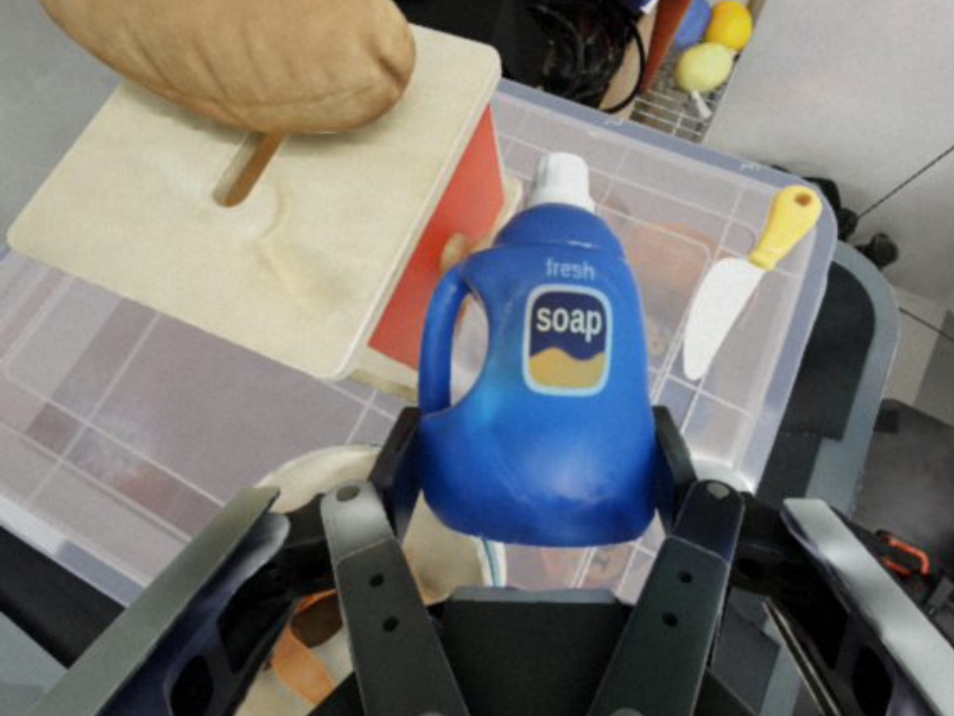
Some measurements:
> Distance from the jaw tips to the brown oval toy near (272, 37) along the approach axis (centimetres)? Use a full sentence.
Along where the gripper points, the separation between its tips and the brown oval toy near (272, 37) is 1.2 centimetres.
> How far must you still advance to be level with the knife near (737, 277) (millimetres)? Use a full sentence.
In the pointing direction, the distance still to close between the jaws and the knife near (737, 277) is 118 millimetres.
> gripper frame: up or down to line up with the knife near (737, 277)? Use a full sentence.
To aim directly at the knife near (737, 277), the end effector must shift, in its own frame, up.
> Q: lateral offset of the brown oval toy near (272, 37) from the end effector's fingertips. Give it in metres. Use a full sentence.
The side-to-side move that centers the gripper on the brown oval toy near (272, 37) is 0.075 metres left.
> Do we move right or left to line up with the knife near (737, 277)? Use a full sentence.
The lateral correction needed for the knife near (737, 277) is to the right.
